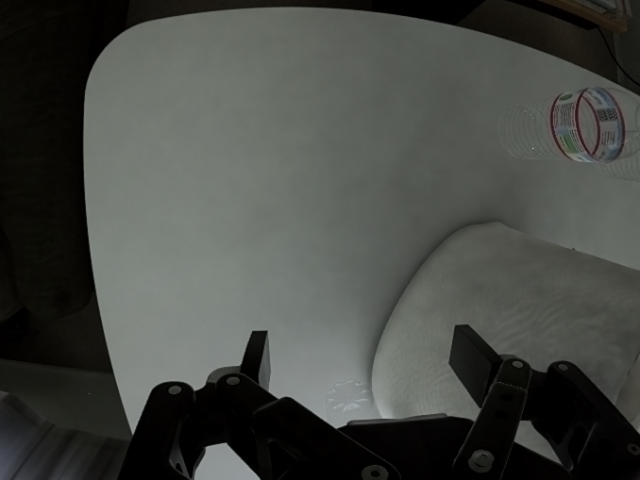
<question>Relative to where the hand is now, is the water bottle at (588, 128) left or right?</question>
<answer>Right, as far as I can tell.</answer>
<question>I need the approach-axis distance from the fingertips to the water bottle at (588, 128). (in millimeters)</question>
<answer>58 mm from the fingertips.</answer>
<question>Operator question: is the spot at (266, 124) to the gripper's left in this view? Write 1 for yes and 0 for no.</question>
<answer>1</answer>
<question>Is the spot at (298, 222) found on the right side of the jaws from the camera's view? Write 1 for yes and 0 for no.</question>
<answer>0</answer>
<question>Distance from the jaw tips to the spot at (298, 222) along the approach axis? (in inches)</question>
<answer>It's 8 in.</answer>
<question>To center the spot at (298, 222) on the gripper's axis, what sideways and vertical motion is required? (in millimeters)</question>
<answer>Move the gripper 30 mm left and 27 mm up.</answer>
